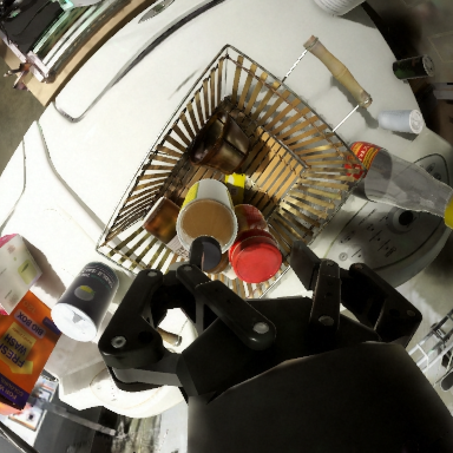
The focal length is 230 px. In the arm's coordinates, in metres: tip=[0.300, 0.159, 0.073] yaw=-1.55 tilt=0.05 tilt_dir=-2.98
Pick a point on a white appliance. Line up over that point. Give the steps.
White appliance: pixel (132, 33)
Going straight down, the gripper lands at: (231, 208)
Gap right in the picture ≈ -0.160 m
Gap up in the picture ≈ 0.290 m
Picture right, in the arm's axes = (cos(yaw), sin(yaw)) = (cos(-1.55), sin(-1.55)) = (0.021, -1.000)
Picture up, in the arm's axes = (-sin(yaw), cos(yaw)) = (1.000, 0.021)
Move = gap right * picture right + gap up * picture up = -0.160 * (0.021, -1.000) + 0.290 * (1.000, 0.021) = (0.287, 0.166) m
New position = tip + move = (0.300, 0.159) + (0.287, 0.166) = (0.587, 0.325) m
Distance to move = sqrt(0.287^2 + 0.166^2) = 0.332 m
Lined up before moving (within 0.02 m)? 0.332 >= 0.02, so no
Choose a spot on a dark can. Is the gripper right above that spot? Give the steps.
Dark can: pixel (78, 303)
Going straight down, the gripper lands at: (231, 208)
Gap right in the picture ≈ -0.224 m
Gap up in the picture ≈ -0.146 m
Picture right, in the arm's axes = (cos(yaw), sin(yaw)) = (cos(-1.55), sin(-1.55)) = (0.021, -1.000)
Picture up, in the arm's axes = (-sin(yaw), cos(yaw)) = (1.000, 0.021)
Move = gap right * picture right + gap up * picture up = -0.224 * (0.021, -1.000) + (-0.146) * (1.000, 0.021) = (-0.151, 0.221) m
New position = tip + move = (0.300, 0.159) + (-0.151, 0.221) = (0.149, 0.380) m
Distance to move = sqrt((-0.151)^2 + 0.221^2) = 0.268 m
Lined up (within 0.02 m)? 0.268 >= 0.02, so no
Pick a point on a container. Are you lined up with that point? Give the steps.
Container: pixel (202, 201)
Going straight down, the gripper lands at: (231, 208)
Gap right in the picture ≈ -0.033 m
Gap up in the picture ≈ 0.012 m
Picture right, in the arm's axes = (cos(yaw), sin(yaw)) = (cos(-1.55), sin(-1.55)) = (0.021, -1.000)
Picture up, in the arm's axes = (-sin(yaw), cos(yaw)) = (1.000, 0.021)
Move = gap right * picture right + gap up * picture up = -0.033 * (0.021, -1.000) + 0.012 * (1.000, 0.021) = (0.011, 0.033) m
New position = tip + move = (0.300, 0.159) + (0.011, 0.033) = (0.311, 0.192) m
Distance to move = sqrt(0.011^2 + 0.033^2) = 0.035 m
Lined up (within 0.02 m)? 0.035 >= 0.02, so no
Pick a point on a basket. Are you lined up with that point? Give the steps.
Basket: pixel (355, 91)
Going straight down, the gripper lands at: (231, 208)
Gap right in the picture ≈ 0.148 m
Gap up in the picture ≈ 0.151 m
Picture right, in the arm's axes = (cos(yaw), sin(yaw)) = (cos(-1.55), sin(-1.55)) = (0.021, -1.000)
Picture up, in the arm's axes = (-sin(yaw), cos(yaw)) = (1.000, 0.021)
Move = gap right * picture right + gap up * picture up = 0.148 * (0.021, -1.000) + 0.151 * (1.000, 0.021) = (0.154, -0.145) m
New position = tip + move = (0.300, 0.159) + (0.154, -0.145) = (0.454, 0.014) m
Distance to move = sqrt(0.154^2 + (-0.145)^2) = 0.212 m
Lined up (within 0.02 m)? 0.212 >= 0.02, so no
